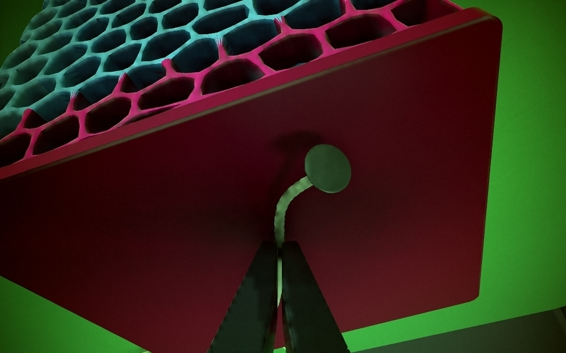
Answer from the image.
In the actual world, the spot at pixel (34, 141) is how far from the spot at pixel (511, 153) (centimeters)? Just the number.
35.0
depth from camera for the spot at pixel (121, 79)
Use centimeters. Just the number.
10.7
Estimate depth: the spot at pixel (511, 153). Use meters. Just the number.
0.360
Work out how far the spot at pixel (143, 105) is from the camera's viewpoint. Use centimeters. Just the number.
9.9
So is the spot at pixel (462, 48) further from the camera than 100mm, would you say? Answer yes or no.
No.
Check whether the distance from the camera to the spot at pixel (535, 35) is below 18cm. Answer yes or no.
No.
